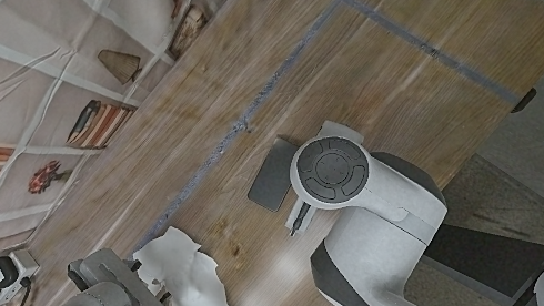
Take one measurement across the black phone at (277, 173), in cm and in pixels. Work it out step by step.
Physical size ~ 16.8 cm
Edge pixels: (261, 206), (292, 143)
Size in pixels = sqrt((292 - 261)**2 + (206 - 143)**2) = 70 px
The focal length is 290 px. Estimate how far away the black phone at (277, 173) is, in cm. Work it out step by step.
Depth = focal length * physical size / size in pixels = 290 * 16.8 / 70 = 69.6 cm
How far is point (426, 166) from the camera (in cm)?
67.1
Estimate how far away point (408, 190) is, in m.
0.302
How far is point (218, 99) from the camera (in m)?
0.786
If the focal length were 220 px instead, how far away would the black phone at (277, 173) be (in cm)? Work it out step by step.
Depth = focal length * physical size / size in pixels = 220 * 16.8 / 70 = 52.8 cm
